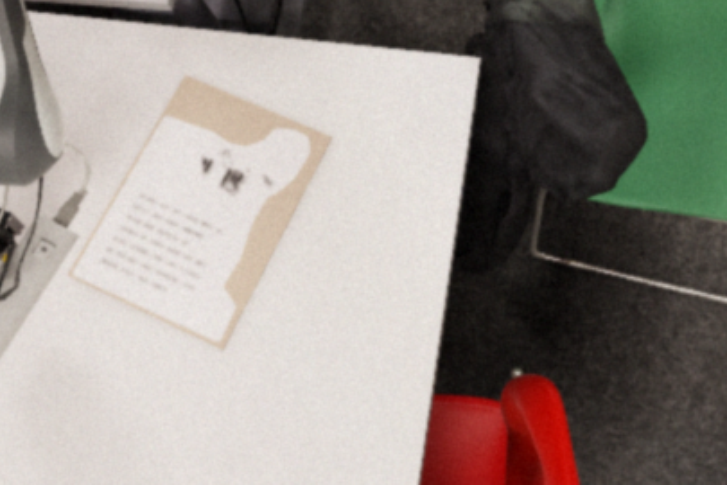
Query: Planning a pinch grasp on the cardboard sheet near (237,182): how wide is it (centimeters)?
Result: Probably around 22 centimeters.
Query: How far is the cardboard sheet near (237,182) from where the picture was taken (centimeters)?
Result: The camera is 123 centimeters from the cardboard sheet near (237,182).
